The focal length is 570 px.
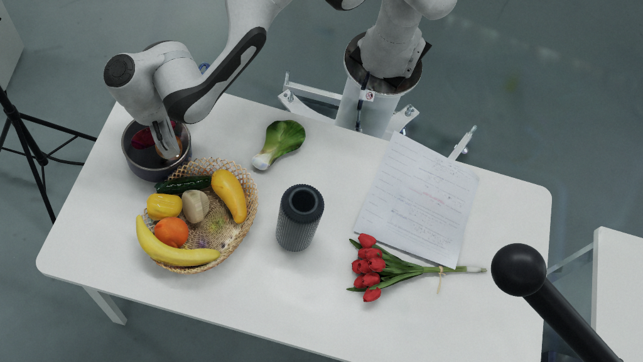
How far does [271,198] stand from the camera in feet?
4.764

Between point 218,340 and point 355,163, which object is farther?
point 218,340

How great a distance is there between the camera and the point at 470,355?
4.425 feet

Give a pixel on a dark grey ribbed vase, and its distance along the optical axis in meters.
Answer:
(293, 213), 1.223 meters

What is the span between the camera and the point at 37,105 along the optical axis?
90.72 inches

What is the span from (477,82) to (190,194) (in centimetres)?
176.0

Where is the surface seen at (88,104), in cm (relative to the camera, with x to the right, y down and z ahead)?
(-95.0, -31.2, 233.7)

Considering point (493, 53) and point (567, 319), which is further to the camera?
point (493, 53)

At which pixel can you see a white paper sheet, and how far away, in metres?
[417, 180], 1.532 metres

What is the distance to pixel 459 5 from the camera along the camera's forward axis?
286.9 centimetres

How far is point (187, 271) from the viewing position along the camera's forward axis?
1308 millimetres

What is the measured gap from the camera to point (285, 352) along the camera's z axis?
2.022 metres

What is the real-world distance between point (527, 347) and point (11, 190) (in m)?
1.856

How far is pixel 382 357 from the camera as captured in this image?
1318mm

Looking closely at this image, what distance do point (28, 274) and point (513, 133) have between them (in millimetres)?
2050

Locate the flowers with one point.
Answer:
[407, 270]

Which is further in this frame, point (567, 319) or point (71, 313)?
point (71, 313)

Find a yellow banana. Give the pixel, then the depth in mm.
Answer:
[198,255], 1306 mm

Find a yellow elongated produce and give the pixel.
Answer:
(224, 184)

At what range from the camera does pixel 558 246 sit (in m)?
2.357

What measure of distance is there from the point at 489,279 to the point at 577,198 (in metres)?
1.248

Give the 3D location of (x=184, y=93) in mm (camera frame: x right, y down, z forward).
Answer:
(-266, -169, 1114)
